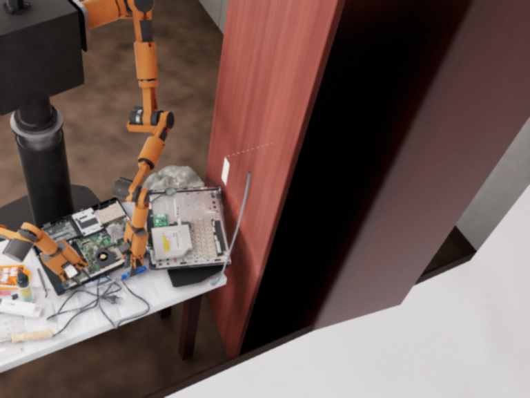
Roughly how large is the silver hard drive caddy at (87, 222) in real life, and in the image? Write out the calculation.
True span ≈ 7.5 cm
Edge pixels: (78, 228), (97, 217)
Span in pixels = √((97 − 78)² + (228 − 217)²) = 22 px
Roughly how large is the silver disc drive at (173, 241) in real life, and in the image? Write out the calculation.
True span ≈ 13.0 cm
Edge pixels: (152, 244), (191, 239)
Span in pixels = √((191 − 152)² + (244 − 239)²) = 39 px
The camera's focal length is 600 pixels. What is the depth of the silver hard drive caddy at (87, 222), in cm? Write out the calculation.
Depth = focal length × true span ÷ span in pixels = 600 × 7.5 ÷ 22 = 204.5 cm
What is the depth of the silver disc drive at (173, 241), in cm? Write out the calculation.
Depth = focal length × true span ÷ span in pixels = 600 × 13.0 ÷ 39 = 200.0 cm
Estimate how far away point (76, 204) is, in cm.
260.5
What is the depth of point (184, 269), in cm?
206.7
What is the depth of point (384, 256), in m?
2.477
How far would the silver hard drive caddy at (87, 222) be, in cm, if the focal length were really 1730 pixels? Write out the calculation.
Depth = focal length × true span ÷ span in pixels = 1730 × 7.5 ÷ 22 = 589.8 cm
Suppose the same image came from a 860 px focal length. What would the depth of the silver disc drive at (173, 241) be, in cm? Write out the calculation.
Depth = focal length × true span ÷ span in pixels = 860 × 13.0 ÷ 39 = 286.7 cm
